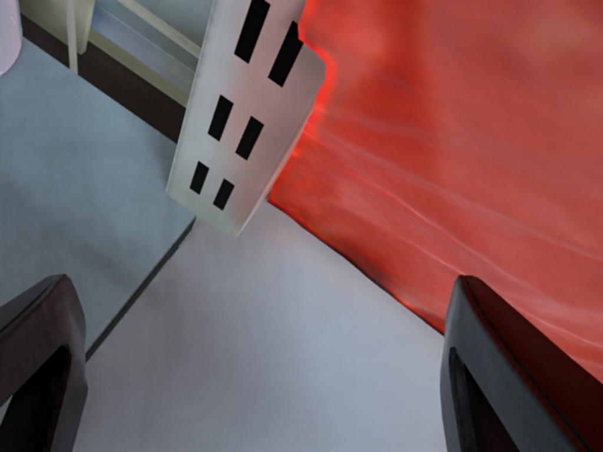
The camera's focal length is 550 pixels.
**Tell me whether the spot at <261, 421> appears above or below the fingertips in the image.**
below

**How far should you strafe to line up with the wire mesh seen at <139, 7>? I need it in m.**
0.043 metres to the left

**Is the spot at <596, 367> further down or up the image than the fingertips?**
down

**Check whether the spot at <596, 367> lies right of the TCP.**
yes

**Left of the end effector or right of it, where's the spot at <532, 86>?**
right

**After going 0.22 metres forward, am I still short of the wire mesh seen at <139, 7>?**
no

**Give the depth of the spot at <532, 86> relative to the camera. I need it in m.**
0.085 metres

